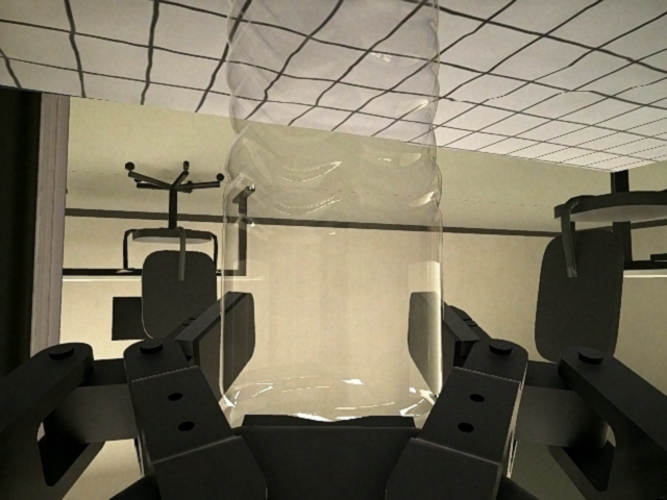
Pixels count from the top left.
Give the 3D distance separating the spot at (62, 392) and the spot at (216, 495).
About 56 millimeters.
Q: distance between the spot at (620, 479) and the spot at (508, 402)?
About 29 millimeters.
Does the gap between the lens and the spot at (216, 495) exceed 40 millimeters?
Yes.
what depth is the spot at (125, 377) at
About 106 millimeters.
